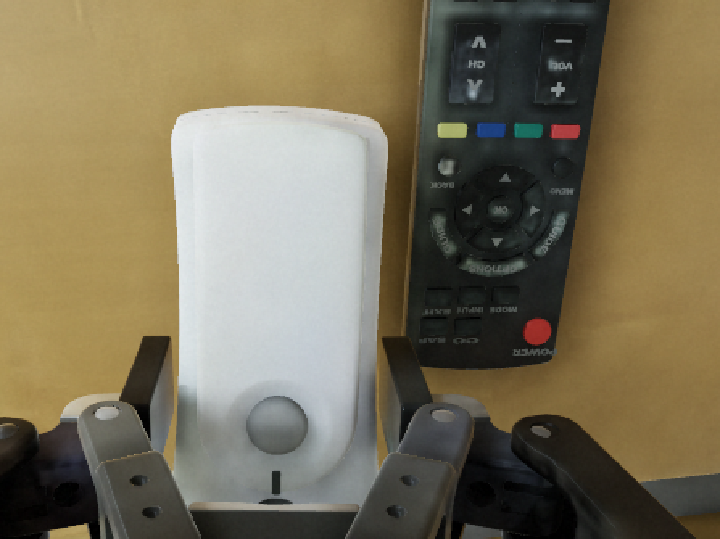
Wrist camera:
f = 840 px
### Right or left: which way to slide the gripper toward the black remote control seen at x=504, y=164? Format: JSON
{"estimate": "right"}

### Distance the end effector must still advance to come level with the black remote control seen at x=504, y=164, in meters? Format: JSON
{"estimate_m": 0.038}

